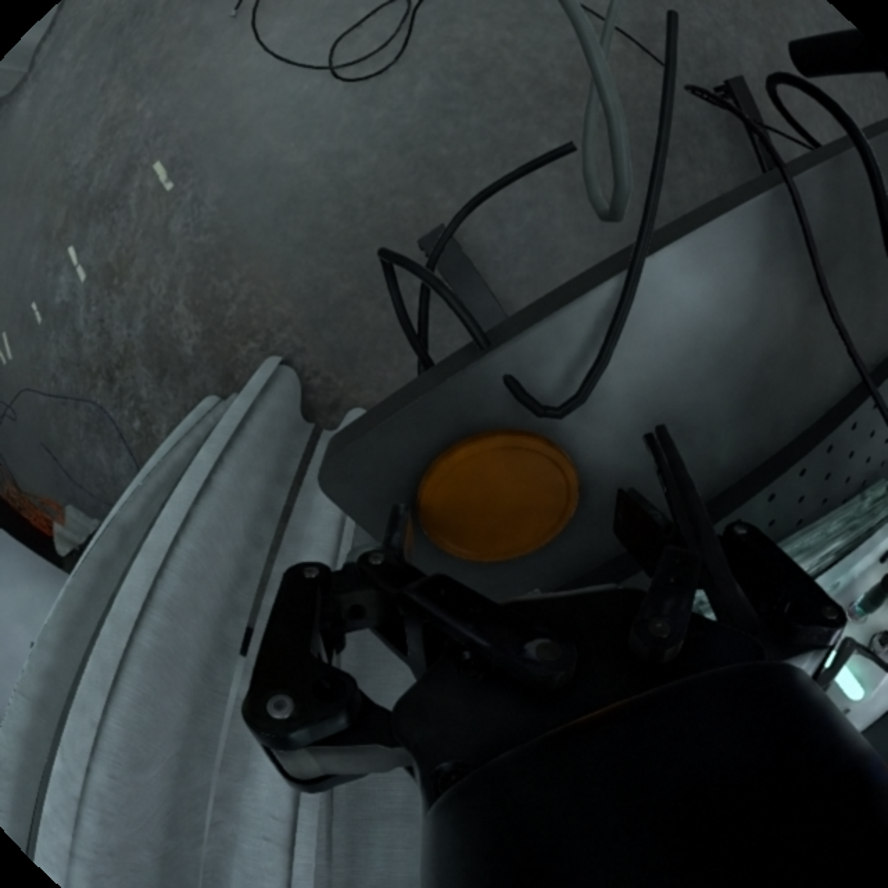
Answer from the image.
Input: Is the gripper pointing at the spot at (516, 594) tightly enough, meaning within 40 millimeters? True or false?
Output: False.
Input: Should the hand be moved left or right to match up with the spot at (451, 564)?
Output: Left.
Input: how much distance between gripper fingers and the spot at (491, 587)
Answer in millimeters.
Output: 59 millimeters.
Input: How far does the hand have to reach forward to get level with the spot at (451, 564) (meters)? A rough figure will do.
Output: 0.01 meters.
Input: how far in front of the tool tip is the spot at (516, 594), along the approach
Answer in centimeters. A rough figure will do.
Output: 2 centimeters.
